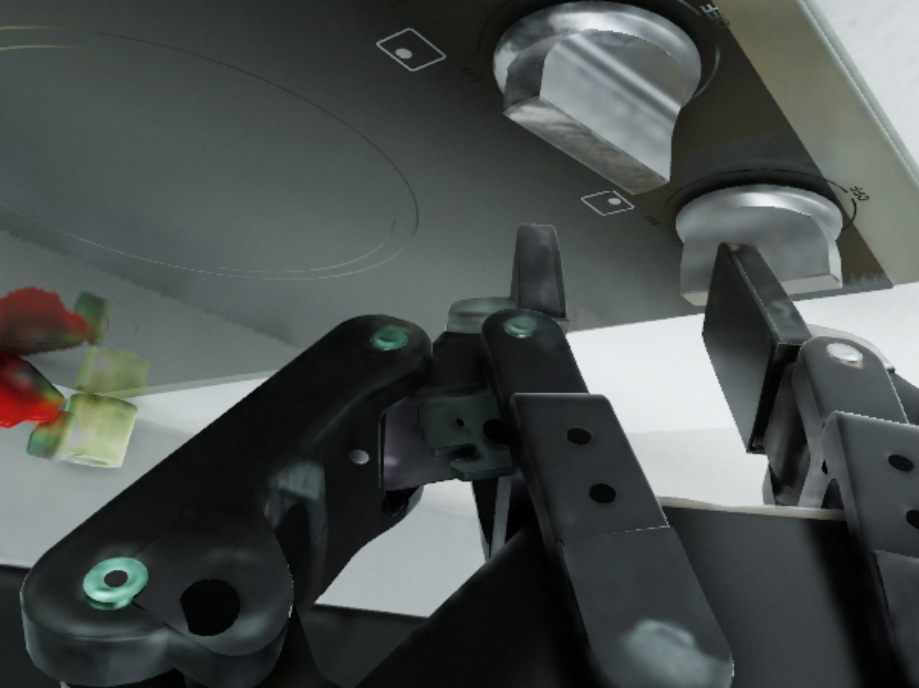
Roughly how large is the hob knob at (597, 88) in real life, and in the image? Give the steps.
Real span ≈ 3.0 cm
Opposite edges: (560, 149), (646, 10)
Apparent span = √((646 − 560)² + (149 − 10)²) = 163 px
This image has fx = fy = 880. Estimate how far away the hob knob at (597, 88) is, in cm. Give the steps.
Depth = focal length × real span / apparent span = 880 × 3.0 / 163 = 16.2 cm
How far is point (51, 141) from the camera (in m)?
0.240
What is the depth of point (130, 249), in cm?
30.7
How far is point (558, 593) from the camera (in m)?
0.080
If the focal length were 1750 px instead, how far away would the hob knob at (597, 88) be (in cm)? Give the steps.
Depth = focal length × real span / apparent span = 1750 × 3.0 / 163 = 32.2 cm
